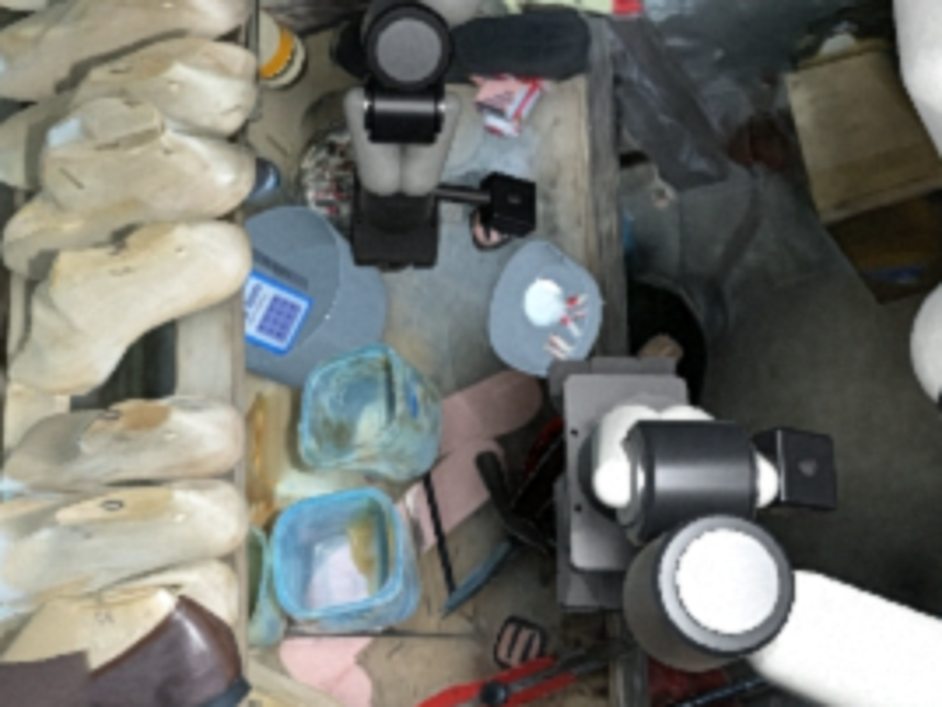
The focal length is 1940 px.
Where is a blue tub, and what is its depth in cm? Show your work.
Position in the image: (344, 565)
Edges: (273, 577), (416, 548)
Span in pixels = √((416 − 273)² + (577 − 548)²) = 146 px
Real span ≈ 11.8 cm
Depth = focal length × real span / span in pixels = 1940 × 11.8 / 146 = 156.8 cm
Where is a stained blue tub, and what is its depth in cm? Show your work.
Position in the image: (341, 404)
Edges: (301, 411), (440, 411)
Span in pixels = 440 − 301 = 139 px
Real span ≈ 11.9 cm
Depth = focal length × real span / span in pixels = 1940 × 11.9 / 139 = 166.1 cm
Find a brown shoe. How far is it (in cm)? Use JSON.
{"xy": [33, 705], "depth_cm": 130.5}
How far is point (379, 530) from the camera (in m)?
1.609
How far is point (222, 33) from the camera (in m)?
1.499
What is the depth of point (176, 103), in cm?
144.8
